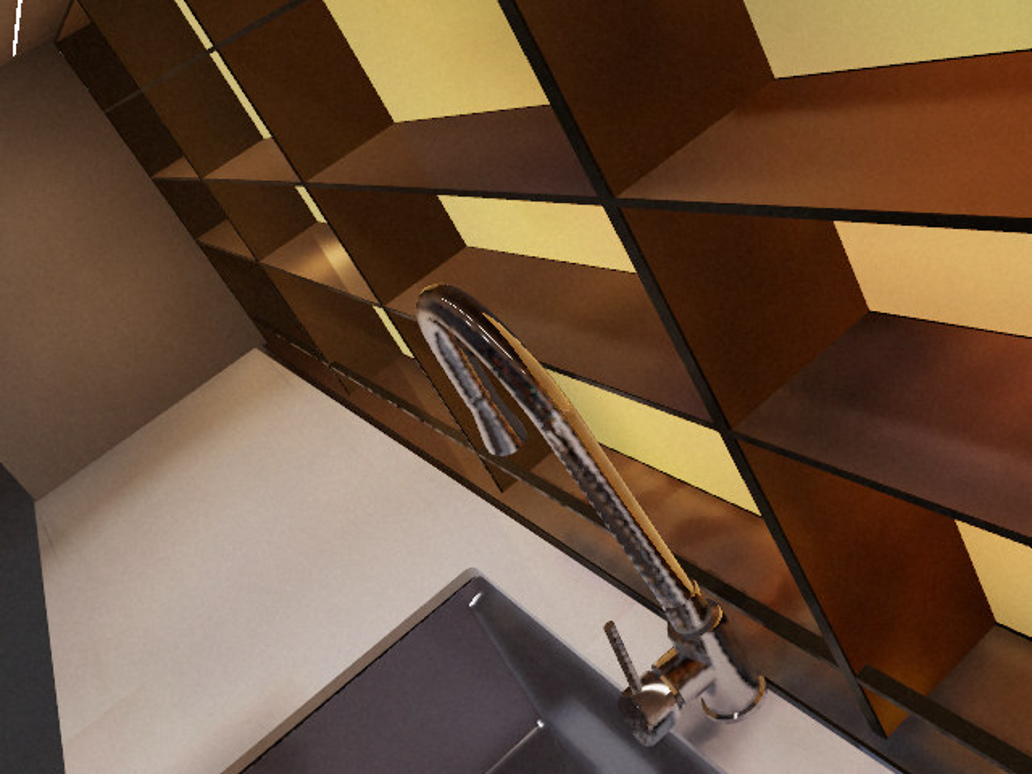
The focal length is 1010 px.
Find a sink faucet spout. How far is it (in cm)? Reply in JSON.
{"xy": [466, 329], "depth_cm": 64.4}
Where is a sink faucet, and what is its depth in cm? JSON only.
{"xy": [707, 639], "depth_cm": 71.6}
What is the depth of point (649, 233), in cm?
51.7
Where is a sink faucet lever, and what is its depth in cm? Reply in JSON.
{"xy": [650, 697], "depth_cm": 71.6}
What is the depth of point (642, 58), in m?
0.497
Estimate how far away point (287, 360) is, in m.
2.055
